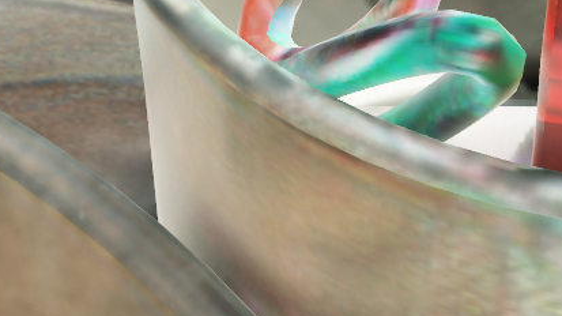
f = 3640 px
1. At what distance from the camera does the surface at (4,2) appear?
approximately 29.0 inches
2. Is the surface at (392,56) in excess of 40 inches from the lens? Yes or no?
no
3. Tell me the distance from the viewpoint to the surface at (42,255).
approximately 24.7 inches
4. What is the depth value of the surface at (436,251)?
approximately 22.6 inches
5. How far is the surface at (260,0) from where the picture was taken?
approximately 24.0 inches
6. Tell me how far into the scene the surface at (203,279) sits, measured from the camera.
approximately 23.6 inches
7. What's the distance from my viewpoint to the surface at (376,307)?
approximately 23.2 inches
